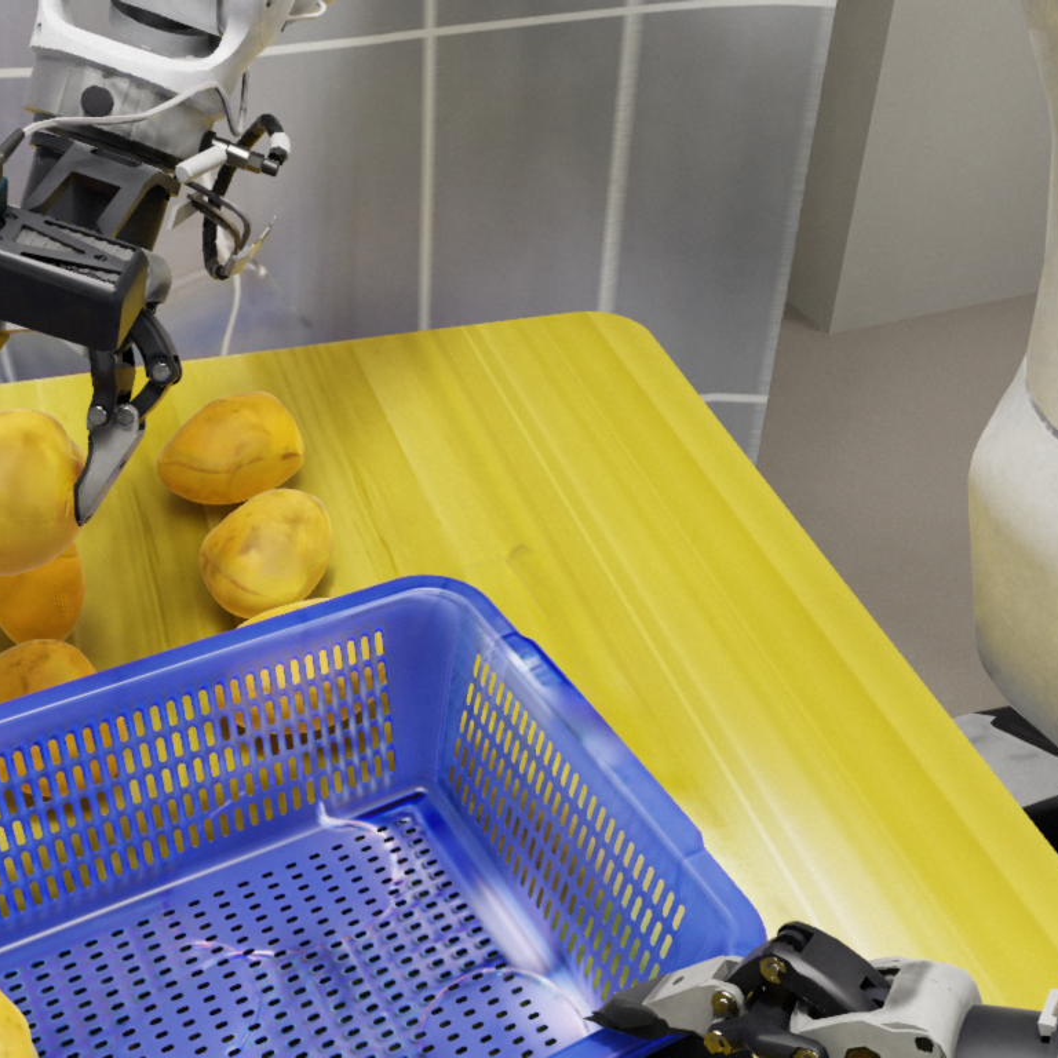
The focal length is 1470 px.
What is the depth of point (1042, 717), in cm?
79.3
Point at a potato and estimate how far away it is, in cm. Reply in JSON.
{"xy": [15, 526], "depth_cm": 59.6}
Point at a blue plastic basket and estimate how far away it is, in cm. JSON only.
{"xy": [433, 628], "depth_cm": 69.3}
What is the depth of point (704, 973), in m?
0.476
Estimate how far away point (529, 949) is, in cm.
65.4
